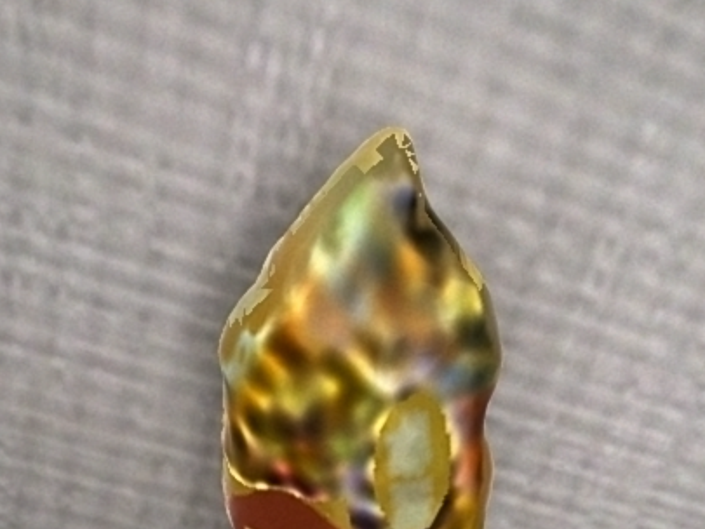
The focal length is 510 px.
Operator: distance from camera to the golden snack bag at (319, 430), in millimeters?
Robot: about 77 millimeters
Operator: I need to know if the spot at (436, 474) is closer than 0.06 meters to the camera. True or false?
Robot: false
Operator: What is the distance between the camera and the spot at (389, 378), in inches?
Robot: about 3.0 inches
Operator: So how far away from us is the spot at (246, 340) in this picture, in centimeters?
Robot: about 7.8 centimeters
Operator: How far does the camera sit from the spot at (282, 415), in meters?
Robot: about 0.077 meters
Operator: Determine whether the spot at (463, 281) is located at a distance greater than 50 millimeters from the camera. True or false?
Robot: true
